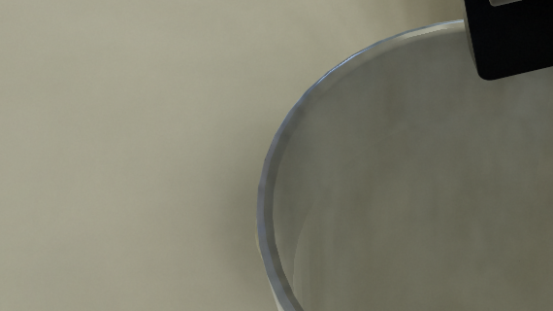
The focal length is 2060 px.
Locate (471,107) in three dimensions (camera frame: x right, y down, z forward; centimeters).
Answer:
(3.8, -0.9, 40.1)

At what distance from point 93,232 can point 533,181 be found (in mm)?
286

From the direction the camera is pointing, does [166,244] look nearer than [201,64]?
Yes

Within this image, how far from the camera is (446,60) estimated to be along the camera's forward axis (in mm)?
391

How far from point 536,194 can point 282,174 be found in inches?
2.83

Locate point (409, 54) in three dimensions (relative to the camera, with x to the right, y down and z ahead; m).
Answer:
(0.025, -0.019, 0.387)

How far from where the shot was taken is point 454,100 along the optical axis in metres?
0.399

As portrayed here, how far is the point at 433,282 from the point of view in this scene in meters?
0.441

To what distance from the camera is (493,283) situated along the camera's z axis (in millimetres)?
442

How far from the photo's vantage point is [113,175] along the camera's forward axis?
27.32 inches

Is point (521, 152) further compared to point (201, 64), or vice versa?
point (201, 64)

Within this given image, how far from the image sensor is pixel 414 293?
17.40 inches

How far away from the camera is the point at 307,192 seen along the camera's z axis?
1.260 feet

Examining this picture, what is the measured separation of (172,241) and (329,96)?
30.6 cm

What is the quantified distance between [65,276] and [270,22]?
126 millimetres

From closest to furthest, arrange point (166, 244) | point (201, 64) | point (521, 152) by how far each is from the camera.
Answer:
point (521, 152) → point (166, 244) → point (201, 64)

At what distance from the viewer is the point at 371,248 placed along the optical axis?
42.2 cm

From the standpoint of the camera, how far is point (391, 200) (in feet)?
1.361

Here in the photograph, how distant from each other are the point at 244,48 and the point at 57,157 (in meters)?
0.080

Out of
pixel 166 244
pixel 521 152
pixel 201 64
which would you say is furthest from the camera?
pixel 201 64

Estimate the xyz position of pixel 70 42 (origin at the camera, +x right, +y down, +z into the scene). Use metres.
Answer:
(-0.072, -0.040, 0.723)
